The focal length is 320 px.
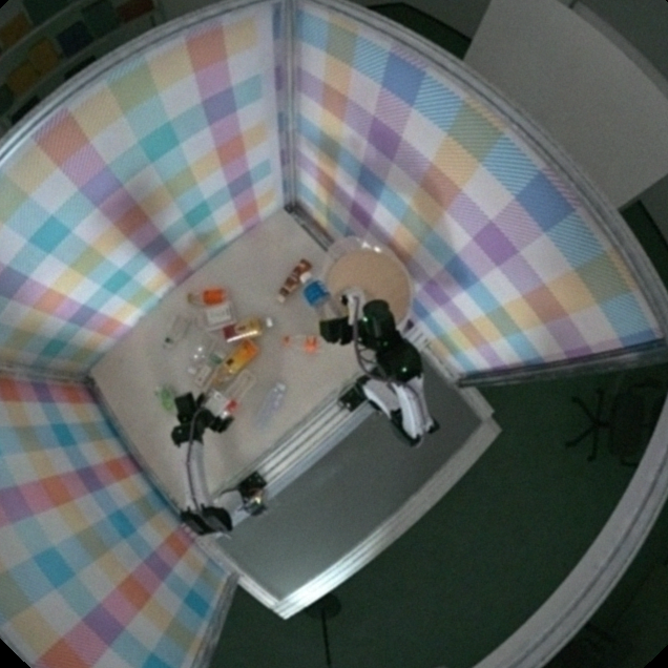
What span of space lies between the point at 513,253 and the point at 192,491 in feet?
2.964

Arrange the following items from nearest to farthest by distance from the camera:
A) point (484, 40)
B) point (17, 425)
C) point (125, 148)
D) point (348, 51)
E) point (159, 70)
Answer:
point (159, 70) < point (348, 51) < point (125, 148) < point (17, 425) < point (484, 40)

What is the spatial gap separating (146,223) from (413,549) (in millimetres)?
2288

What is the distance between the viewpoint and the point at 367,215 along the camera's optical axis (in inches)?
37.48

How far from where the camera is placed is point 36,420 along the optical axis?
658 mm

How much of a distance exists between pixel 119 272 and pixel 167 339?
1.100 ft

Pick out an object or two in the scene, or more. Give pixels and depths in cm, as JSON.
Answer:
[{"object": "plastic bottle", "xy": [324, 309], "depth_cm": 78.4}]

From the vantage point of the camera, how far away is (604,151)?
854 mm

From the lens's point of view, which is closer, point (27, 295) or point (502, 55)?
point (27, 295)

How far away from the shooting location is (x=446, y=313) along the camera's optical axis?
97.7 centimetres

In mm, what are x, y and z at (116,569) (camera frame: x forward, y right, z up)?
(550, -591, -646)

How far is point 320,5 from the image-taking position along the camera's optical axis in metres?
0.382

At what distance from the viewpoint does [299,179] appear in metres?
1.124

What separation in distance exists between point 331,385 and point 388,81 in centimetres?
97.3

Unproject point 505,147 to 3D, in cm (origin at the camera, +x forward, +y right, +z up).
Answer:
(41.4, 28.9, 31.1)

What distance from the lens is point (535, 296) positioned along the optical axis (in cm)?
59.9

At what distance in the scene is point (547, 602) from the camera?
0.215 meters

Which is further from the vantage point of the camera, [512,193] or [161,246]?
[161,246]
